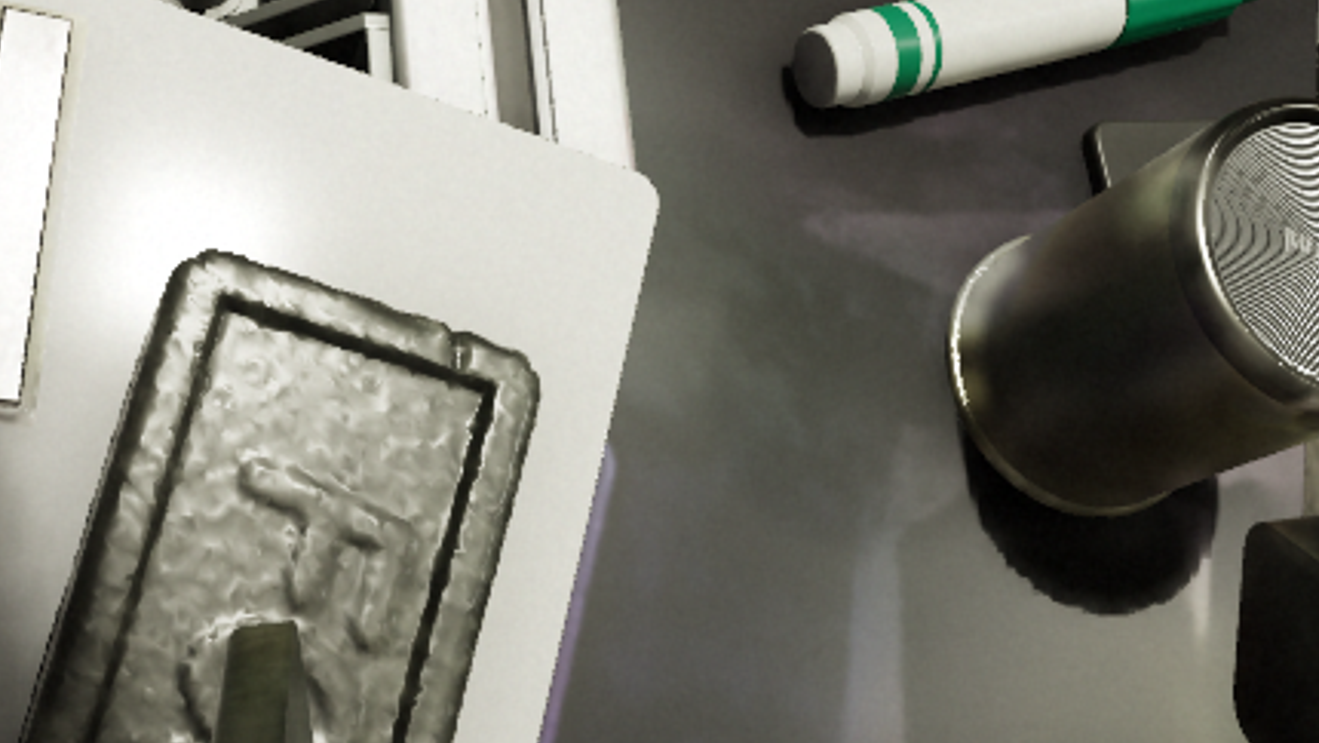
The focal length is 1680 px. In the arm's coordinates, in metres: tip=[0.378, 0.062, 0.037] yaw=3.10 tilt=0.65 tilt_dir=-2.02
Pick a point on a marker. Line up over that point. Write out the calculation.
Marker: pixel (955, 41)
Going straight down, the gripper lands at: (516, 691)
Offset right in the image ≈ 0.119 m
Offset up in the image ≈ 0.126 m
Image right, in the arm's axes = (cos(yaw), sin(yaw)) = (cos(3.10), sin(3.10)) = (-0.999, 0.042)
Image up, in the arm's axes = (-sin(yaw), cos(yaw)) = (-0.042, -0.999)
Move = offset right * image right + offset up * image up = 0.119 * (-0.999, 0.042) + 0.126 * (-0.042, -0.999) = (-0.124, -0.121) m
New position = tip + move = (0.378, 0.062) + (-0.124, -0.121) = (0.254, -0.059) m
Length of the move = sqrt((-0.124)^2 + (-0.121)^2) = 0.173 m
Lined up before moving (within 0.02 m)? 0.173 >= 0.02, so no
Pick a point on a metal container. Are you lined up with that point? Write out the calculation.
Metal container: pixel (1228, 320)
Going straight down, the gripper lands at: (516, 691)
Offset right in the image ≈ 0.122 m
Offset up in the image ≈ 0.050 m
Image right, in the arm's axes = (cos(yaw), sin(yaw)) = (cos(3.10), sin(3.10)) = (-0.999, 0.042)
Image up, in the arm's axes = (-sin(yaw), cos(yaw)) = (-0.042, -0.999)
Move = offset right * image right + offset up * image up = 0.122 * (-0.999, 0.042) + 0.050 * (-0.042, -0.999) = (-0.124, -0.045) m
New position = tip + move = (0.378, 0.062) + (-0.124, -0.045) = (0.254, 0.017) m
Length of the move = sqrt((-0.124)^2 + (-0.045)^2) = 0.132 m
Lined up (within 0.02 m)? 0.132 >= 0.02, so no
